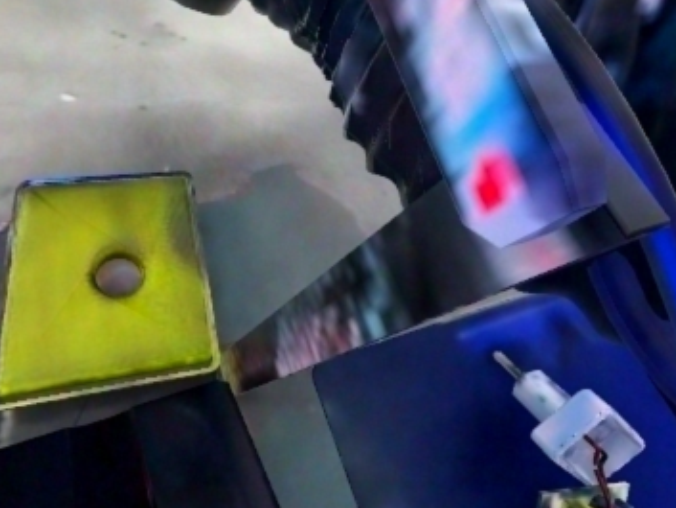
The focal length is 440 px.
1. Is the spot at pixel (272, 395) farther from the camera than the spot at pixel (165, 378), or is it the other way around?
the spot at pixel (272, 395)
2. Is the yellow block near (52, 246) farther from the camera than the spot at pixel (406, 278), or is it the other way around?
the yellow block near (52, 246)
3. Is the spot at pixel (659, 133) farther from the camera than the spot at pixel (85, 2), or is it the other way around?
the spot at pixel (85, 2)
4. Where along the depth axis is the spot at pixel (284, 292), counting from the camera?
about 20.4 centimetres
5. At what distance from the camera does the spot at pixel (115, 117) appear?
about 19.3 centimetres
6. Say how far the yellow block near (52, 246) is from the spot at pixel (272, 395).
about 10.4 centimetres
